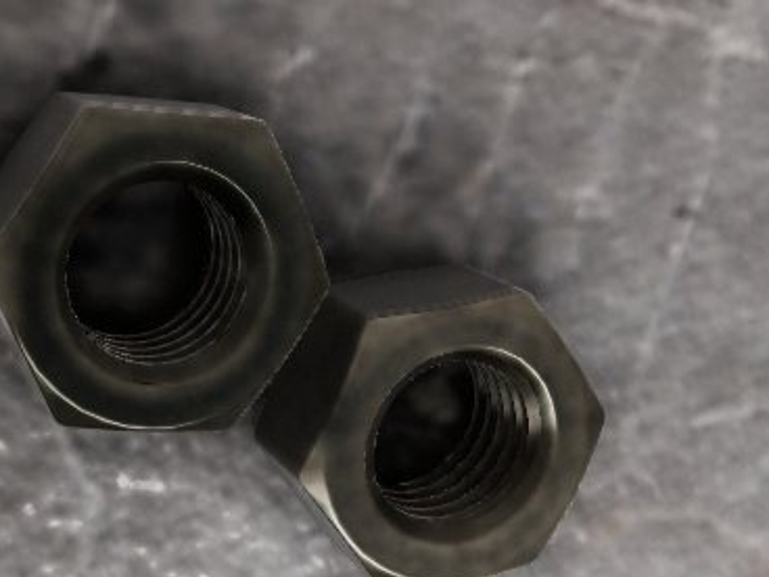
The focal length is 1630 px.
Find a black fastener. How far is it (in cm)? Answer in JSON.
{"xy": [226, 329], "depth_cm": 10.9}
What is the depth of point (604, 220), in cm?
12.6
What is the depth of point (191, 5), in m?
0.112
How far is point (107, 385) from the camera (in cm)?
10.7
